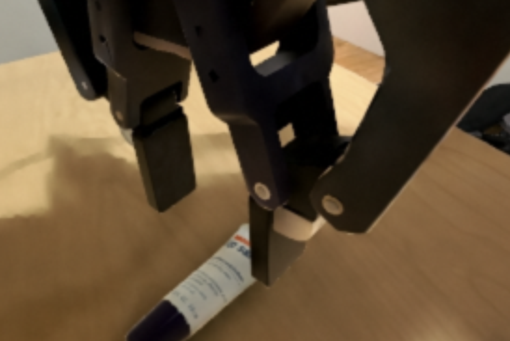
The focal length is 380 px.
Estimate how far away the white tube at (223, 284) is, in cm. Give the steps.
Physical span ≈ 2.0 cm
Edge pixels: (204, 263), (236, 297)
Span in the image = √((236 − 204)² + (297 − 263)²) = 47 px
Depth = focal length × physical span ÷ span in the image = 380 × 2.0 ÷ 47 = 16.2 cm
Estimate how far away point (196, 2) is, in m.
0.072
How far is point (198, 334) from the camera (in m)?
0.162
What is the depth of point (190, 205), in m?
0.224
